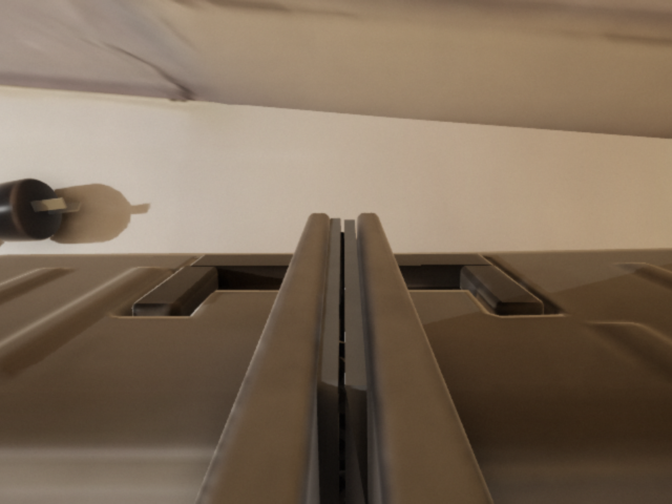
Input: What's the camera depth reading for the black electrical connector at 33,203? Answer in inches.
Output: I'd estimate 11.2 inches.
Input: What's the distance to point 124,113 from the camera position? Answer in inches.
Output: About 12.6 inches from the camera.
Input: Under 6.9 inches from the camera, point 148,203?
Output: no
Input: Which is closer to where the photo was taken from, point 145,17 or point 533,155?
Output: It looks like point 145,17 is nearer.
Input: Give me the range from the camera to point 387,61. Answer in inches.
Output: Point 387,61 sits about 10.1 inches away.
Input: How far is the black electrical connector at 33,203 from point 2,41? Answer in inches.
Output: About 3.6 inches.
